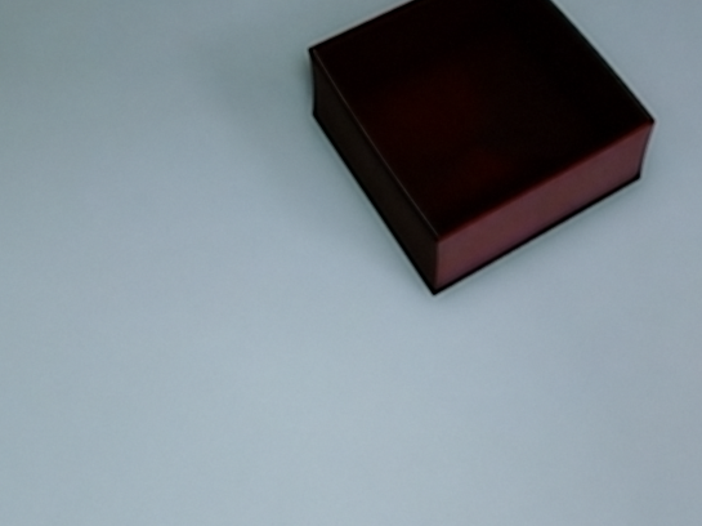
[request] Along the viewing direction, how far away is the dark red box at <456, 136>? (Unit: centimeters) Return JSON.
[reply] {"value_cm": 44.5}
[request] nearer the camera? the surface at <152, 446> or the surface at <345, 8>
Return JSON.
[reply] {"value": "surface at <152, 446>"}
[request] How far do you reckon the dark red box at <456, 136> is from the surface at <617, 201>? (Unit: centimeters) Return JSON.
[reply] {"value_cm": 8.7}
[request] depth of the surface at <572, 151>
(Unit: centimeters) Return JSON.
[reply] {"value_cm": 43.5}
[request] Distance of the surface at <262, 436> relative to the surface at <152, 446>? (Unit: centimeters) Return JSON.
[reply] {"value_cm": 4.7}
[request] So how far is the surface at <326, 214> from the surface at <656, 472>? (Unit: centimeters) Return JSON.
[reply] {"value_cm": 19.3}
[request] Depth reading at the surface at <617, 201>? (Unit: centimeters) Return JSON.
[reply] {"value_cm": 42.2}
